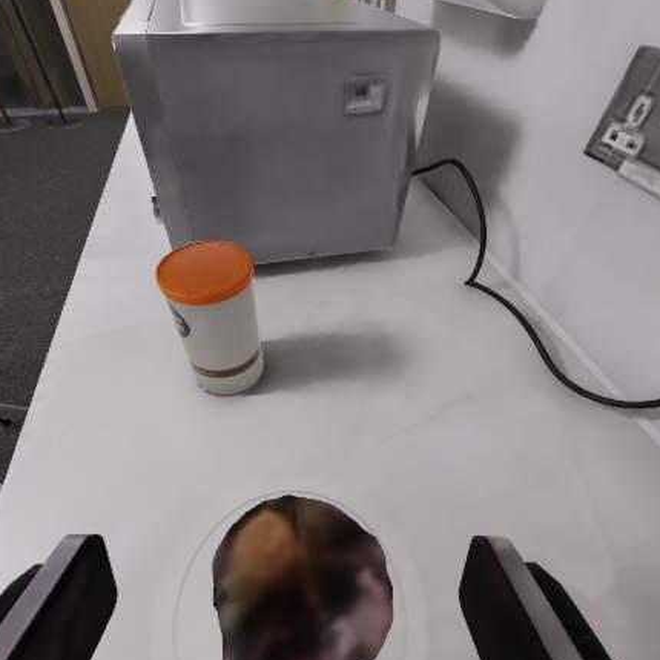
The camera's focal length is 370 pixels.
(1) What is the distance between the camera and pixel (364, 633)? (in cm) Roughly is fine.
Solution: 8 centimeters.
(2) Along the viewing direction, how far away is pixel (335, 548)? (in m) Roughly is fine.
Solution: 0.10 meters.
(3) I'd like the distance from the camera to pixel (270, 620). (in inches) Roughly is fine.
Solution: 3 inches.
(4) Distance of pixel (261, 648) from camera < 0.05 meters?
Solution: No.
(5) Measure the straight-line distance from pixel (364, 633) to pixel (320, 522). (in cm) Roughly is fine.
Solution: 3 centimeters.
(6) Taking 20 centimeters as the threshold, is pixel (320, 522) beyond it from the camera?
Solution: No.
